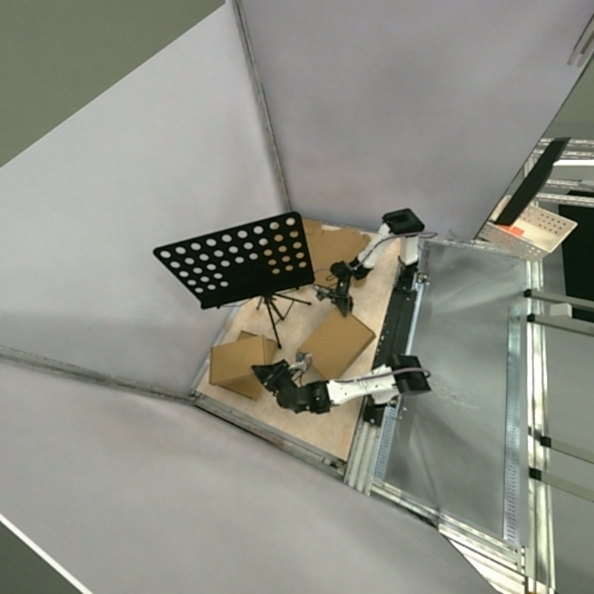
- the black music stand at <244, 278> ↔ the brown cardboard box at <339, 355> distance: 18 inches
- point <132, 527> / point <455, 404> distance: 41 inches
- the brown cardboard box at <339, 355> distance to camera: 38 inches
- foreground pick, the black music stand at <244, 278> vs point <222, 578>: Point <222, 578>
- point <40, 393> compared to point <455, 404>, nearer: Point <40, 393>
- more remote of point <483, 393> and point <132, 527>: Point <483, 393>
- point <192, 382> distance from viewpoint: 45 inches
